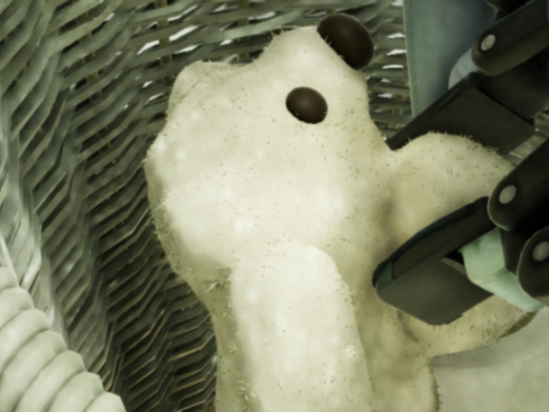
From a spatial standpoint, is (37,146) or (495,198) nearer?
(495,198)

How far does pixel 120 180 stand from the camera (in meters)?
0.288

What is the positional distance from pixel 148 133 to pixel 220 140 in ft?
0.248

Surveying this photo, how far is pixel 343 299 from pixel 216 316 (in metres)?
0.044

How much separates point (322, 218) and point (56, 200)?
2.82 inches

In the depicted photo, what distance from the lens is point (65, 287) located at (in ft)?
0.892

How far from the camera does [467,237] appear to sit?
0.216m

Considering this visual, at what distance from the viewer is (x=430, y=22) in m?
0.254

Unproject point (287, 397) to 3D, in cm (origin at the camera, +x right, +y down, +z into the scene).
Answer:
(0.3, 3.8, 20.4)

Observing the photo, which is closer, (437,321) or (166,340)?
(437,321)

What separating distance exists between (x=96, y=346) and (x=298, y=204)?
0.109 metres

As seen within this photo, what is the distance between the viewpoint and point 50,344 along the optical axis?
0.088m

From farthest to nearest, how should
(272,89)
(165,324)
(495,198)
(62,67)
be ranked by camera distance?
(165,324) → (62,67) → (272,89) → (495,198)

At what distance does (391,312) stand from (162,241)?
59 millimetres

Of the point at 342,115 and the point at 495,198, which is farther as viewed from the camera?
the point at 342,115

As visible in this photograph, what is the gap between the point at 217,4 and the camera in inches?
11.41

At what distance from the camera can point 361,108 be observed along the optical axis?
0.778ft

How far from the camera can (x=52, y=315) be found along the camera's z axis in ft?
0.835

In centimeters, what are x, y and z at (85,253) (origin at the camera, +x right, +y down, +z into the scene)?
(-5.2, 1.3, 28.0)

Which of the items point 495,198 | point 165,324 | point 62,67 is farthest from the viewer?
point 165,324

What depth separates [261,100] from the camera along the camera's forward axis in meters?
0.225

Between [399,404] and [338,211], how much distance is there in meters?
0.053

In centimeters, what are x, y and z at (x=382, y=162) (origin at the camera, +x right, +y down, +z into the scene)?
(2.5, -1.0, 23.6)
